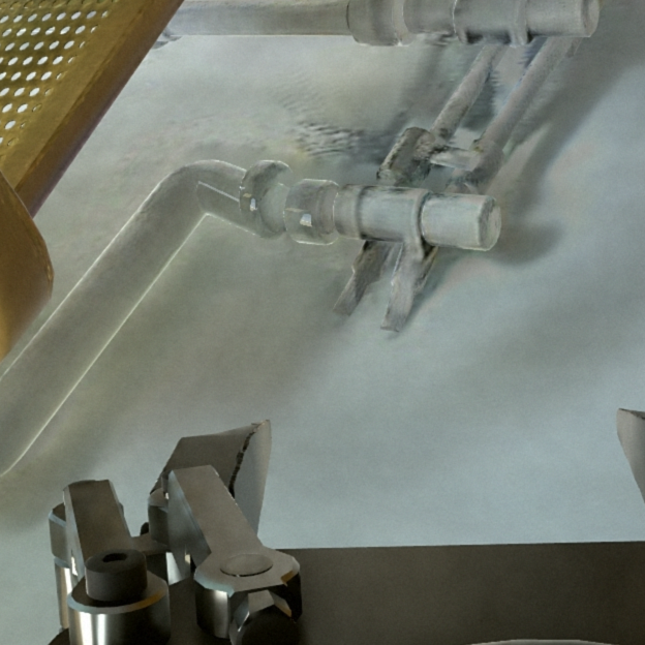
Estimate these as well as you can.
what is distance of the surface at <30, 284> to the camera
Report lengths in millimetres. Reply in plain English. Along the camera's viewing axis, the surface at <30, 284> is 541 mm out.
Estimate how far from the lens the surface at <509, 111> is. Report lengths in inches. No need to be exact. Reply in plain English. The surface at <509, 111> has a depth from the camera of 33 in.
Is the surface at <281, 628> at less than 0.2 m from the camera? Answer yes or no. Yes
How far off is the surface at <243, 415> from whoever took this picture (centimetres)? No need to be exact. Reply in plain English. From where the picture was taken, the surface at <243, 415> is about 75 cm away.
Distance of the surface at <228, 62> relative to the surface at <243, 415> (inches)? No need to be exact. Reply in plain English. Measured in 3D, the distance from the surface at <243, 415> to the surface at <228, 62> is 17 in.
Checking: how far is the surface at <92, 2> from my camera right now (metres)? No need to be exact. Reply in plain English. In camera coordinates, the surface at <92, 2> has a depth of 0.73 m.
